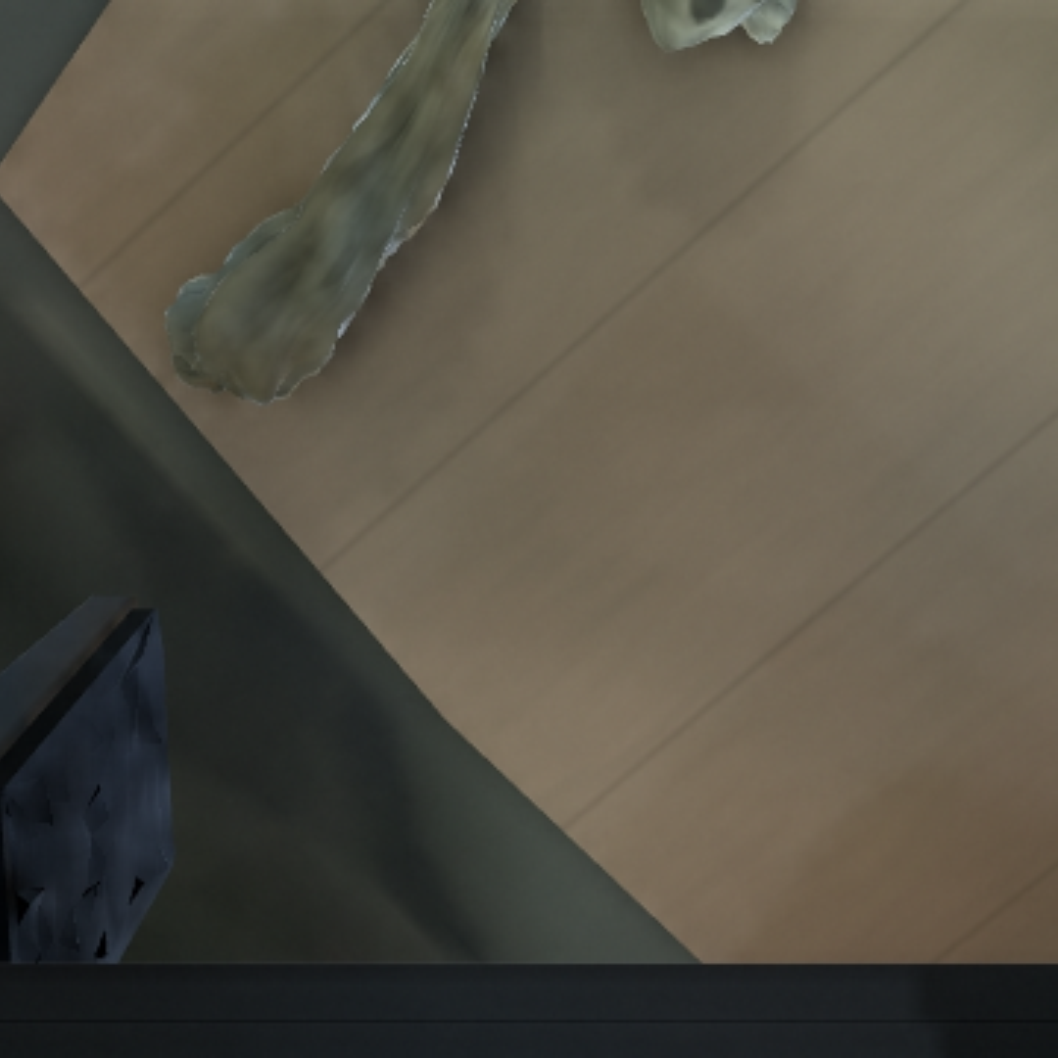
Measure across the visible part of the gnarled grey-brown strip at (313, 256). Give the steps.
Real size ≈ 11.5 cm
Opposite edges: (199, 387), (484, 62)
Size in the image = sqrt((484 - 199)^2 + (387 - 62)^2) = 432 px
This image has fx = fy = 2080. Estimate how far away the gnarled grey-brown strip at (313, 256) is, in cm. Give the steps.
Distance = focal length * real size / size in the image = 2080 * 11.5 / 432 = 55.4 cm
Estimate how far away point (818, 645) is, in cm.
60.8
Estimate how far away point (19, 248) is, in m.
0.592
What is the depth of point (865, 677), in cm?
61.0
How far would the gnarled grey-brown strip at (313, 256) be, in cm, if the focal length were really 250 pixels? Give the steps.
Distance = focal length * real size / size in the image = 250 * 11.5 / 432 = 6.7 cm
